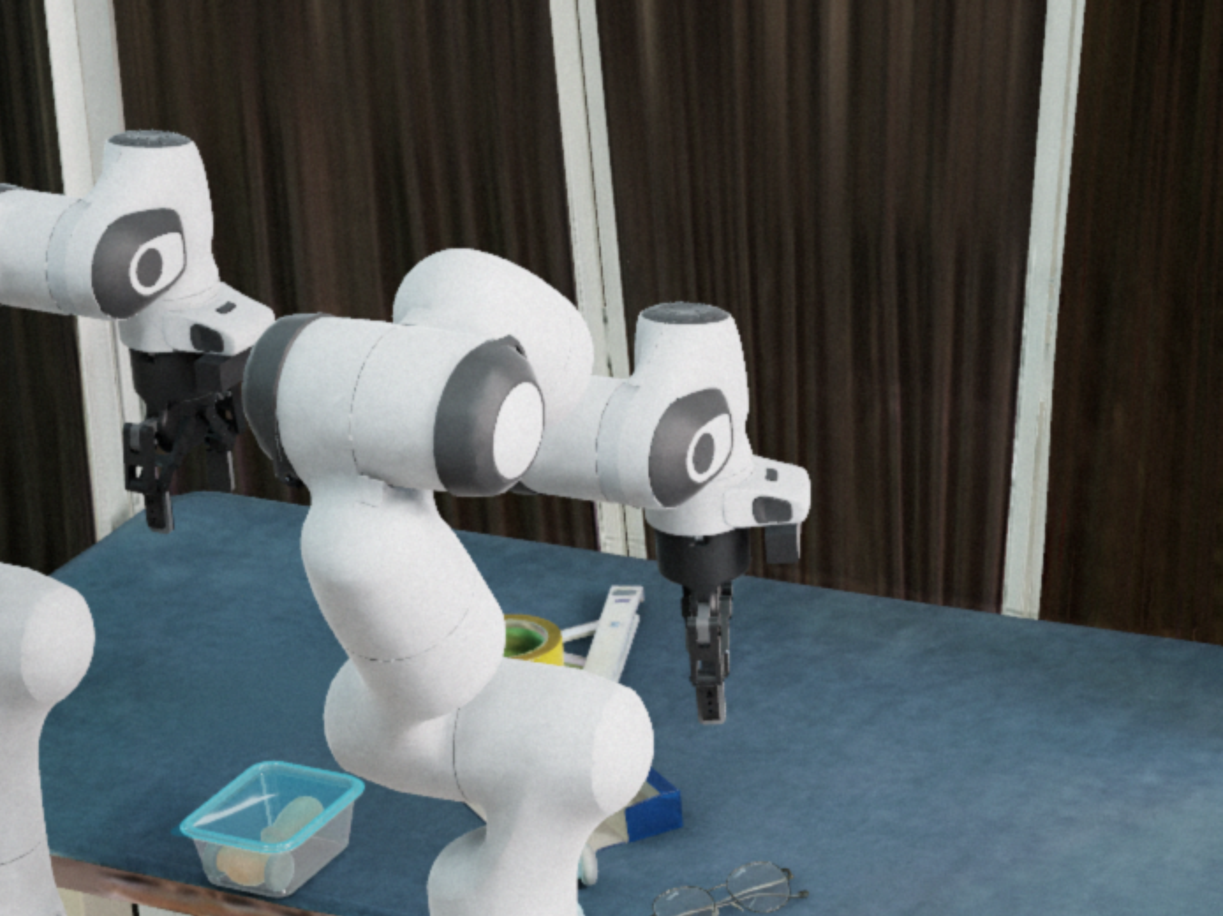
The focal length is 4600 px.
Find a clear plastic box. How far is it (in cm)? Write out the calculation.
Pixel: (289, 871)
Endpoints: (208, 875), (348, 840)
Span in pixels = √((348 − 208)² + (875 − 840)²) = 144 px
Real span ≈ 12.8 cm
Depth = focal length × real span ÷ span in pixels = 4600 × 12.8 ÷ 144 = 408.9 cm
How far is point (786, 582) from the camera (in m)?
4.407
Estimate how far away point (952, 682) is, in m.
4.180
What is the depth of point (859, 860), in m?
3.886
